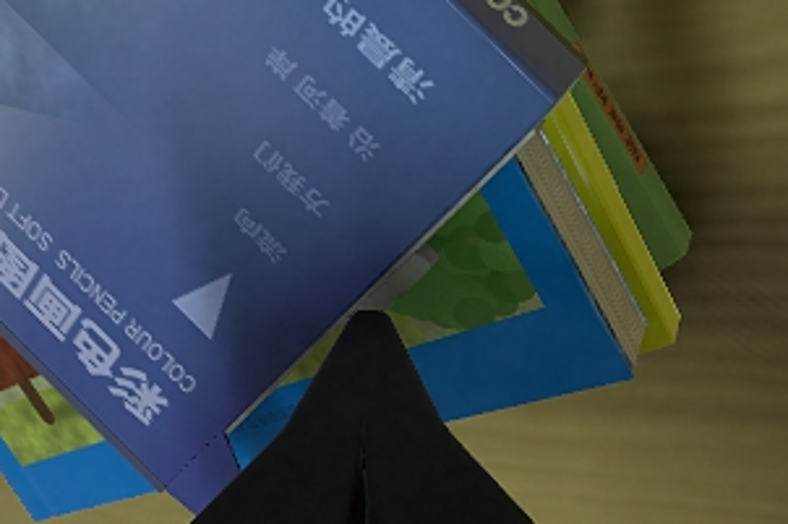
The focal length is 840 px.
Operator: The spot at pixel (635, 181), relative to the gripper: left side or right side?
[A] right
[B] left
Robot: A
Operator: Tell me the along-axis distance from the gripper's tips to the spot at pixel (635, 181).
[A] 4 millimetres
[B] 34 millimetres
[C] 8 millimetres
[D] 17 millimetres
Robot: B
